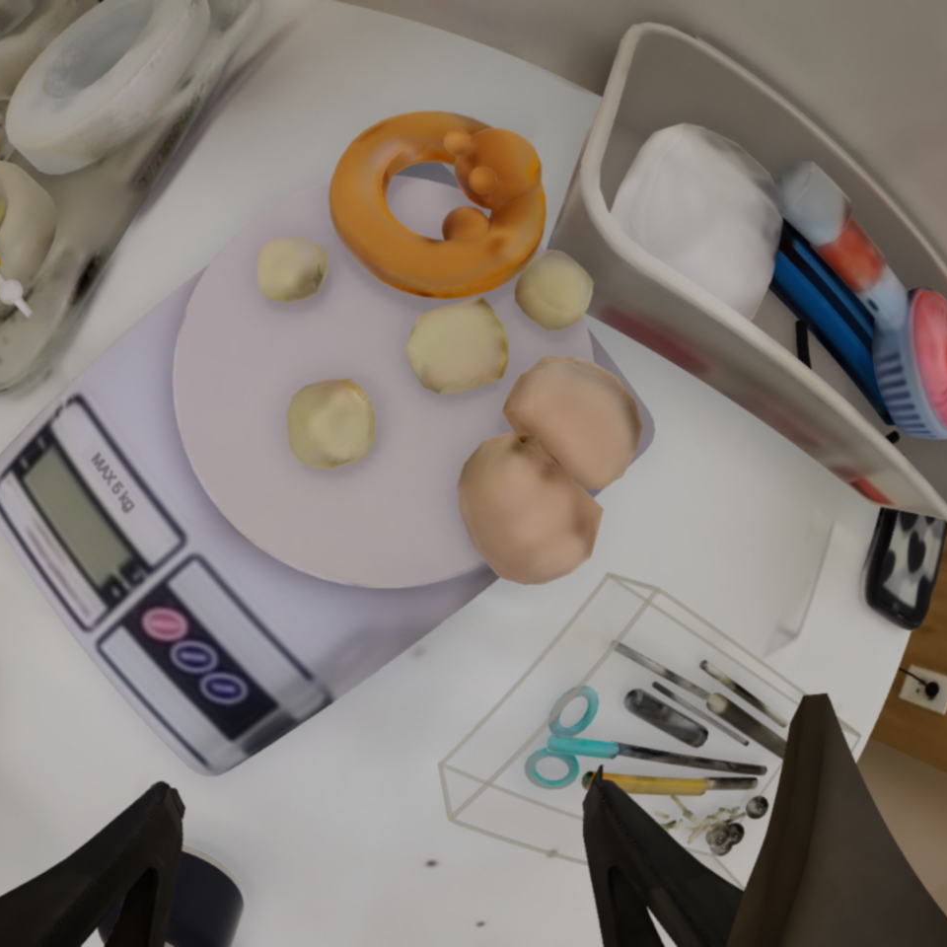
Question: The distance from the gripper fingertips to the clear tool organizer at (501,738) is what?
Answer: 65 mm

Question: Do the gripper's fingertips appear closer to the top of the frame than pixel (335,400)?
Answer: no

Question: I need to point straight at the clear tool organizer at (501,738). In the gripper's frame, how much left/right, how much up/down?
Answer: right 36 mm, down 29 mm

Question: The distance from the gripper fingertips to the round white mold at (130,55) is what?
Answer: 242 mm

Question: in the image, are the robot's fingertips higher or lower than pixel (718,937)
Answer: higher

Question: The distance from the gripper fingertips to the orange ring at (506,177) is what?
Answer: 158 mm

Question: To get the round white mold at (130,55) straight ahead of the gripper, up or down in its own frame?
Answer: up

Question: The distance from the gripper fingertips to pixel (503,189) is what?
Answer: 157 mm

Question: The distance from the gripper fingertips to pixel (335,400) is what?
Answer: 96 mm

